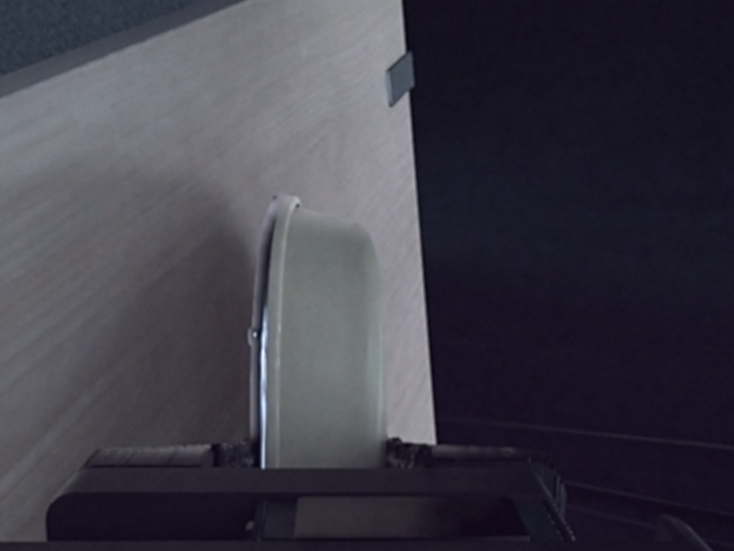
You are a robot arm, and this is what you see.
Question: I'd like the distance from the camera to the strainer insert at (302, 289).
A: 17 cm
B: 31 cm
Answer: A: 17 cm

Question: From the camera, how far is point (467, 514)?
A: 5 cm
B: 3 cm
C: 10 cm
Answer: C: 10 cm

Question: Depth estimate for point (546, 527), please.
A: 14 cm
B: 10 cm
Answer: B: 10 cm

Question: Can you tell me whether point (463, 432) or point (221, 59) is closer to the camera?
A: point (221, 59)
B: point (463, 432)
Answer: A: point (221, 59)

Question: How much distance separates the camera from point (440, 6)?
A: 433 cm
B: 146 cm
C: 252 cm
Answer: B: 146 cm

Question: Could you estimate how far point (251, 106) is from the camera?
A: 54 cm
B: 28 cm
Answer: B: 28 cm

